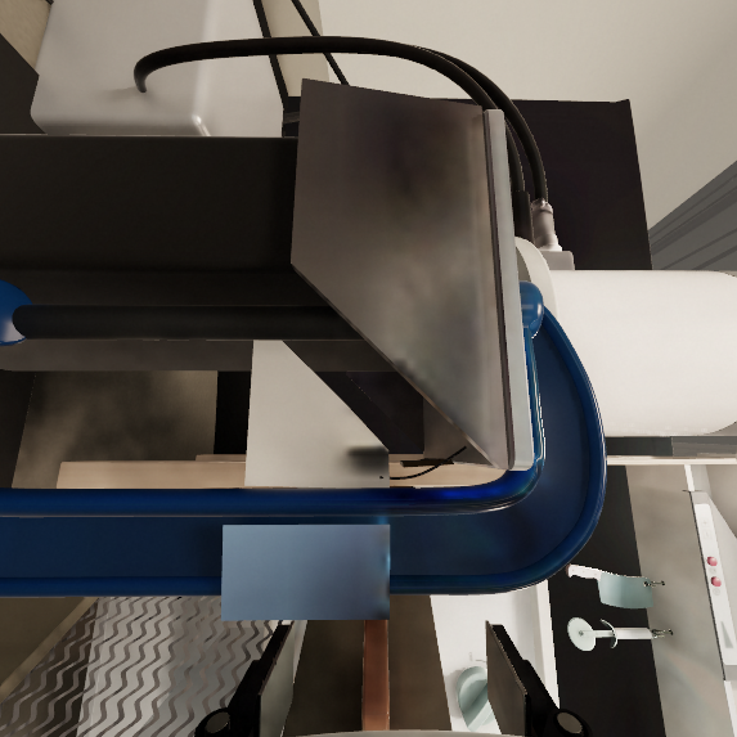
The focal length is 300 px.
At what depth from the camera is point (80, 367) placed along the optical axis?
25.7 centimetres

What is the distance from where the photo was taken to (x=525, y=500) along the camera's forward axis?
9.4 cm

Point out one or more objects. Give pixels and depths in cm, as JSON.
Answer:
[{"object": "cleaver", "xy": [609, 592], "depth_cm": 45.5}, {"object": "pizza cutter", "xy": [582, 628], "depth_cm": 44.7}]

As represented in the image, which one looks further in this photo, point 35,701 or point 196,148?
point 35,701

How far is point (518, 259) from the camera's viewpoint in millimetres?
128

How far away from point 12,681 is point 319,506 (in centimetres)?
22.5

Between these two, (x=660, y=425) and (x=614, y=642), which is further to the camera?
(x=614, y=642)

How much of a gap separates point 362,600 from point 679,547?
0.644m

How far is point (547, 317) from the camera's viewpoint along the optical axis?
10.6 cm

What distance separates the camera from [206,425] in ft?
1.921

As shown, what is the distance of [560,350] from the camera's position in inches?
4.12

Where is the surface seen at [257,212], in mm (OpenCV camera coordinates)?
(-39, -55, 113)

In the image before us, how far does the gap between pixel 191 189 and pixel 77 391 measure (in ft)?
1.161

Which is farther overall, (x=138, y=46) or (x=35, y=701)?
(x=138, y=46)

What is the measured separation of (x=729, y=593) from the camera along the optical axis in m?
0.390

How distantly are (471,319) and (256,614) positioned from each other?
0.362 ft

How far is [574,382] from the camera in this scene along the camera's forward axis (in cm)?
10.2

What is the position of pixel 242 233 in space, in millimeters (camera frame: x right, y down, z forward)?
(-43, -47, 111)
